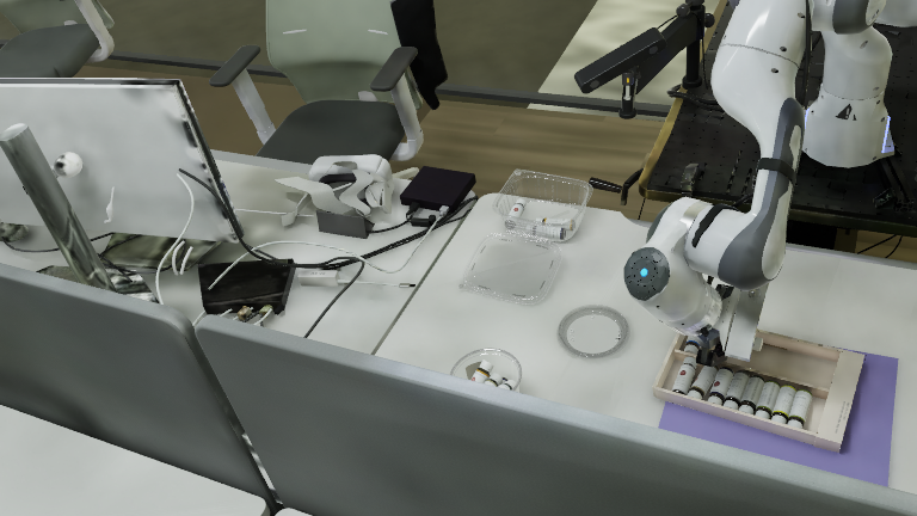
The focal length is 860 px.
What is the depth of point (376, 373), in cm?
97.6
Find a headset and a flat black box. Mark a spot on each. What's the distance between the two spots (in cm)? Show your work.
Headset: pixel (348, 190), depth ≈ 182.3 cm
Flat black box: pixel (455, 188), depth ≈ 185.9 cm
Difference across the image ≈ 22.9 cm
Depth difference = 185.9 - 182.3 = 3.6 cm
Straight-line distance = √(difference across the image² + depth difference²) = √(22.9² + 3.6²) = 23.2 cm
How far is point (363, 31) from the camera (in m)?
2.68
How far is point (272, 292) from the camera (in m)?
1.69
